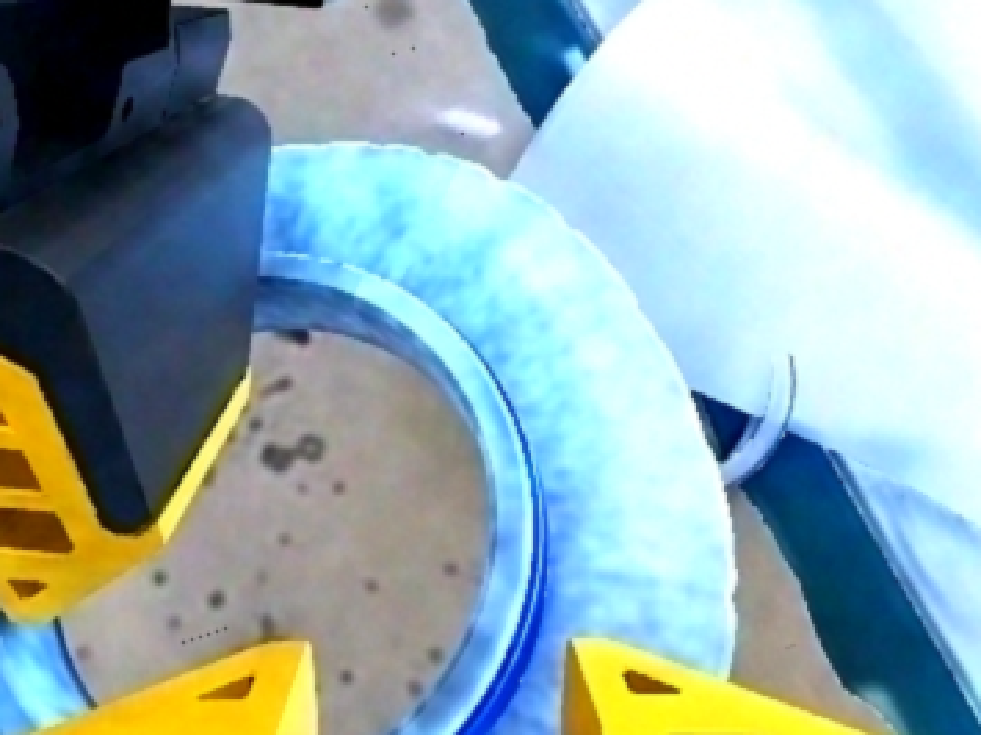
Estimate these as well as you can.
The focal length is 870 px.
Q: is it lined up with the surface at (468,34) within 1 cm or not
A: no
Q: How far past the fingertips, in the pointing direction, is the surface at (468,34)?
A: approx. 26.7 cm
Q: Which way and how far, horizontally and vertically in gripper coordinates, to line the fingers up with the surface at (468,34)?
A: 1.1 cm to the right, 3.3 cm up
